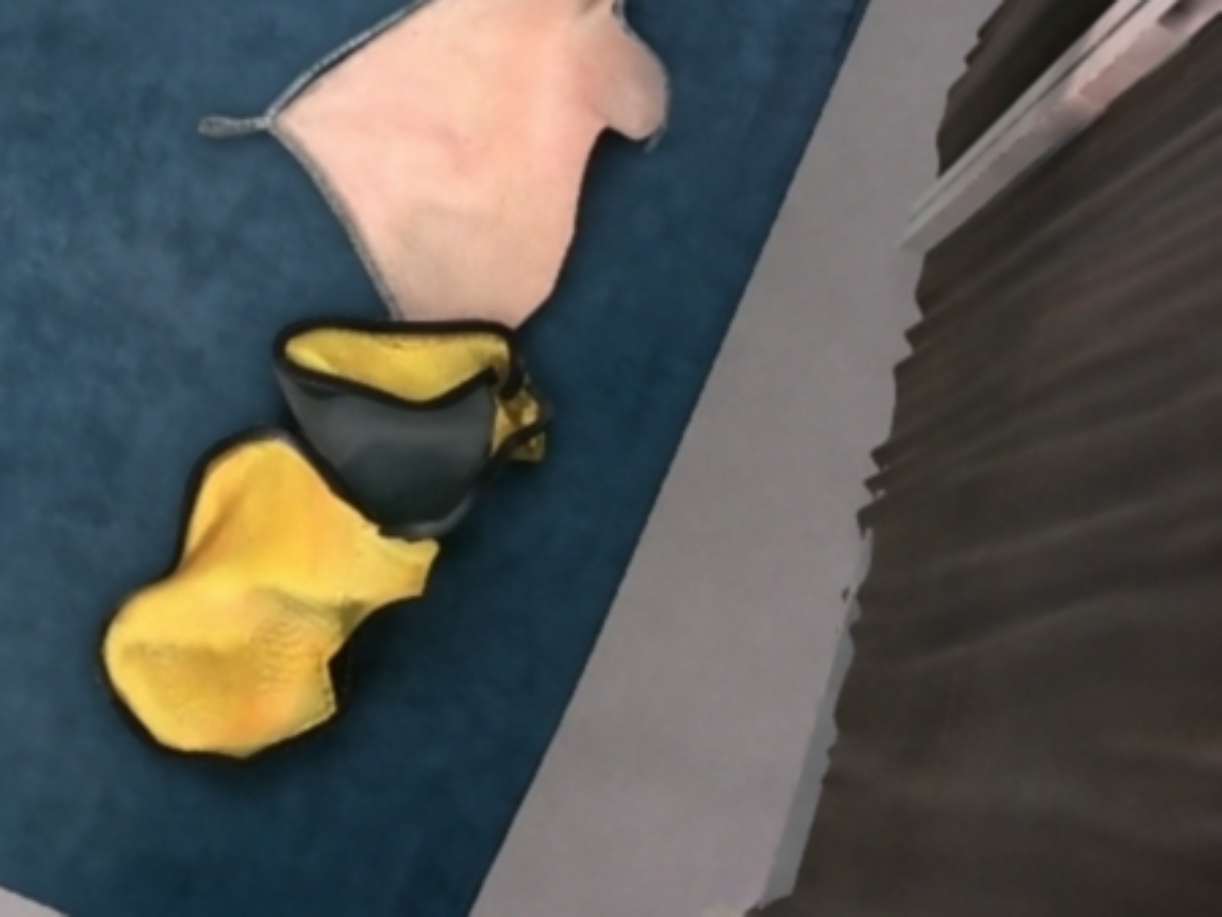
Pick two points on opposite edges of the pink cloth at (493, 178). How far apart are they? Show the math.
Real size ≈ 16.0 cm
Edge pixels: (398, 11), (554, 285)
Apparent size = sqrt((554 - 398)^2 + (285 - 11)^2) = 315 px
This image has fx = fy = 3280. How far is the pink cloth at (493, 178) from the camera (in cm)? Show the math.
Depth = focal length * real size / apparent size = 3280 * 16.0 / 315 = 166.6 cm
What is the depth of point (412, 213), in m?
1.623
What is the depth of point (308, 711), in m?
1.588
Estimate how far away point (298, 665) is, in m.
1.585
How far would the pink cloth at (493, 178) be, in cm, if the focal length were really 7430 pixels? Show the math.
Depth = focal length * real size / apparent size = 7430 * 16.0 / 315 = 377.4 cm
